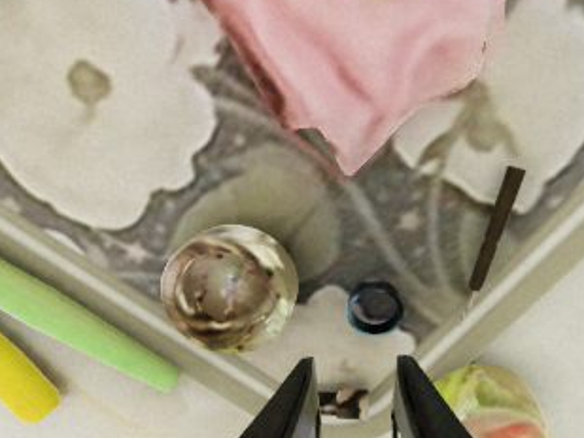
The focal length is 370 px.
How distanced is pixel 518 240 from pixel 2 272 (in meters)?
0.194

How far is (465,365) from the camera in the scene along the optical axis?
14.4 cm

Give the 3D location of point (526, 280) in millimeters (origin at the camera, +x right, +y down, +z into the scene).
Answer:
(93, 24, 128)

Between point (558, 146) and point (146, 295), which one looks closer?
point (558, 146)

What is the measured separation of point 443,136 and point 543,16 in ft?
0.156

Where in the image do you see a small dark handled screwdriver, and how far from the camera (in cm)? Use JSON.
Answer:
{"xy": [511, 180], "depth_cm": 11.3}

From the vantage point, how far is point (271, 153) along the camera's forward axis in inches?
5.28

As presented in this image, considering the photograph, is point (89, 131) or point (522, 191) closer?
point (522, 191)

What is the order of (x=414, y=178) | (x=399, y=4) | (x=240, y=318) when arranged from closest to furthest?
(x=399, y=4) → (x=414, y=178) → (x=240, y=318)

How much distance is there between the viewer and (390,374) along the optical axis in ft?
0.498

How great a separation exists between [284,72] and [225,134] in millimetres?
31

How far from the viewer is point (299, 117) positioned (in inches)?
4.91

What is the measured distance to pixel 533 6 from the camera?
0.103 metres

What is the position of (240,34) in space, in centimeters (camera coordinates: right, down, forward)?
(-1.4, -5.8, 12.1)

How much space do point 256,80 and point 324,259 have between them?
0.223 ft

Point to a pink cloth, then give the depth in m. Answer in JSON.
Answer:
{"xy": [280, 21], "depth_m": 0.113}

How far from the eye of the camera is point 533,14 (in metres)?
0.104

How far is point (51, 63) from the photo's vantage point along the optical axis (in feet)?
0.459

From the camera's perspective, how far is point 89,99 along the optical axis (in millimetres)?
141
